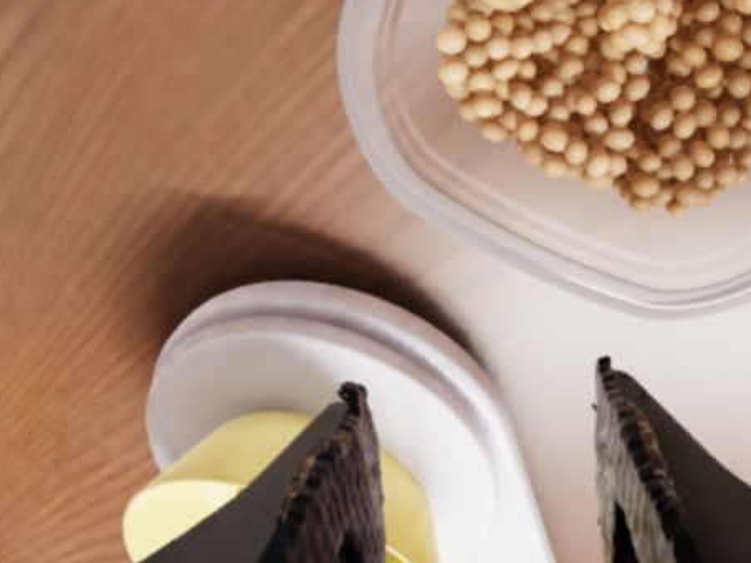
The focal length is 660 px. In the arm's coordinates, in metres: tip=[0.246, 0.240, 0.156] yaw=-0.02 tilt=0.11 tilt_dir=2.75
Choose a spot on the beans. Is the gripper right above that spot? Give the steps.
Beans: pixel (495, 83)
Spot straight below the gripper: (516, 163)
Gap right in the picture ≈ -0.004 m
Gap up in the picture ≈ 0.035 m
Picture right, in the arm's axes = (cos(yaw), sin(yaw)) = (cos(-0.02), sin(-0.02)) = (1.000, -0.020)
Picture up, in the arm's axes = (-sin(yaw), cos(yaw)) = (0.020, 1.000)
Move = gap right * picture right + gap up * picture up = -0.004 * (1.000, -0.020) + 0.035 * (0.020, 1.000) = (-0.003, 0.035) m
Goal = tip + move = (0.246, 0.240) + (-0.003, 0.035) = (0.243, 0.275) m
Length of the move = sqrt((-0.003)^2 + 0.035^2) = 0.035 m
Lined up (within 0.02 m)? 0.035 >= 0.02, so no
